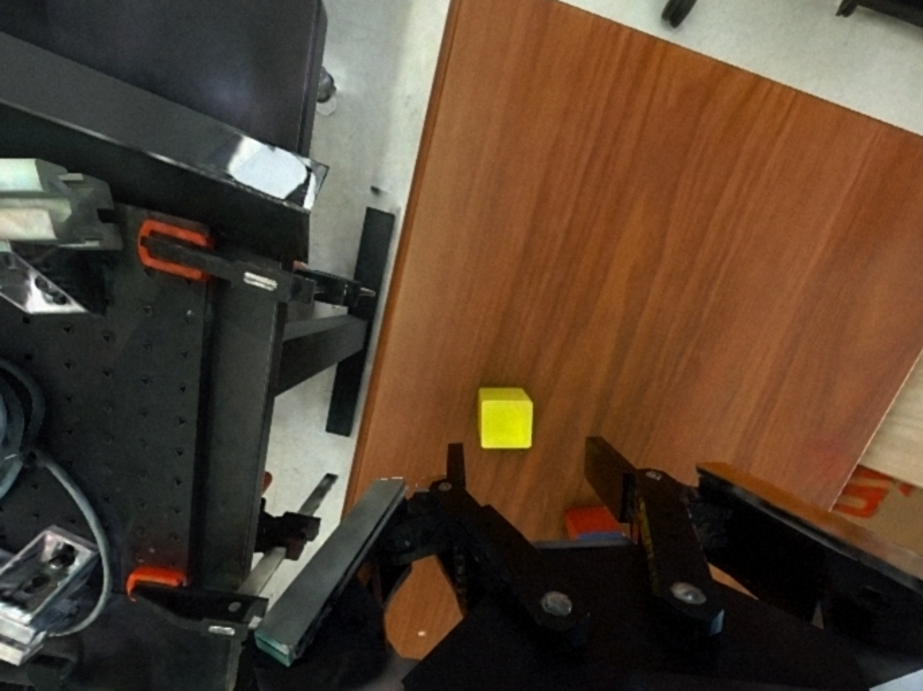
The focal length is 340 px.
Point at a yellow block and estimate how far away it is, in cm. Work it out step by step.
Pixel: (506, 413)
Opposite edges: (505, 388), (505, 447)
Span in the image = 447 - 388 = 59 px
Physical span ~ 3.6 cm
Distance from the camera = focal length * physical span / span in the image = 340 * 3.6 / 59 = 20.7 cm
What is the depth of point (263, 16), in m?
0.207
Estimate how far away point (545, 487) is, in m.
0.240
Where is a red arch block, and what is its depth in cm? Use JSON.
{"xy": [579, 520], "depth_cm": 22.9}
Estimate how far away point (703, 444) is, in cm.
23.6
